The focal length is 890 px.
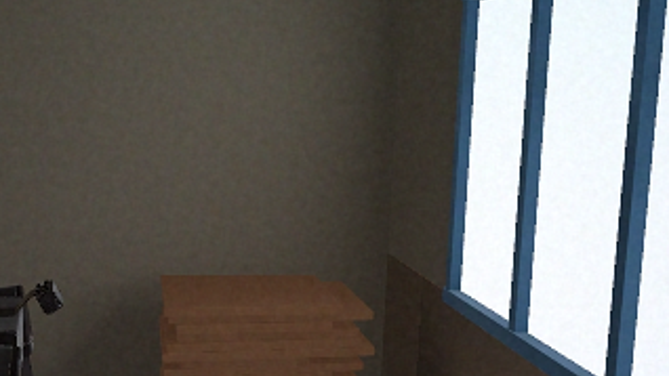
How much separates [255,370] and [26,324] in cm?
147.3

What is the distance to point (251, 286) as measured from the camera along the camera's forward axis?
344.7cm

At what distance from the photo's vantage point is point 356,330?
3228mm

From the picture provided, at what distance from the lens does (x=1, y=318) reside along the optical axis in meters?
1.576

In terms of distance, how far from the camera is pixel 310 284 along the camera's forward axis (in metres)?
3.525

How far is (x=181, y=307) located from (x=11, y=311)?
1.475 metres

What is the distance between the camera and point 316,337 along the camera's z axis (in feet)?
10.496

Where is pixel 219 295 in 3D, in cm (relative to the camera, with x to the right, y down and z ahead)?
(-41.4, 39.3, 328.4)

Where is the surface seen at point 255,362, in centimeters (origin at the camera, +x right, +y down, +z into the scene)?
(-27.6, 61.6, 315.0)

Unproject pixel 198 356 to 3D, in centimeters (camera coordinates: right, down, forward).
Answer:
(-46.0, 57.7, 308.1)

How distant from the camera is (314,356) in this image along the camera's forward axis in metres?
3.166

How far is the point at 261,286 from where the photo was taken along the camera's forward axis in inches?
135.97

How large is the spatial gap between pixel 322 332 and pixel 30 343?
1.522 m

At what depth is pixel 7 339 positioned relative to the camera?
149.4cm

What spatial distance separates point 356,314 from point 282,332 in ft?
0.892

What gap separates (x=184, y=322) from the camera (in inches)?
121.85

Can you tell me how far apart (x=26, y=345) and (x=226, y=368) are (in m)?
1.389

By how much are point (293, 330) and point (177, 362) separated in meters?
0.417
